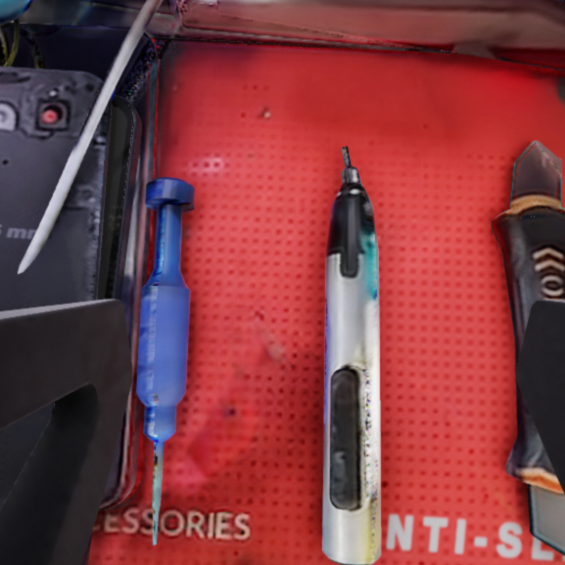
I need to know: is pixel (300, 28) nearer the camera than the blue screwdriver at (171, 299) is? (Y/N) N
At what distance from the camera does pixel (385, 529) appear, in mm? That's 155 mm.
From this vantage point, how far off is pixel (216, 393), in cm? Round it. Somewhere near 16 cm.
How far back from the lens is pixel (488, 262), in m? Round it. I'd say 0.17 m.
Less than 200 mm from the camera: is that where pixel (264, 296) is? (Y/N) Y
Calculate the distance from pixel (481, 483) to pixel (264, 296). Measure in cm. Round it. 9 cm
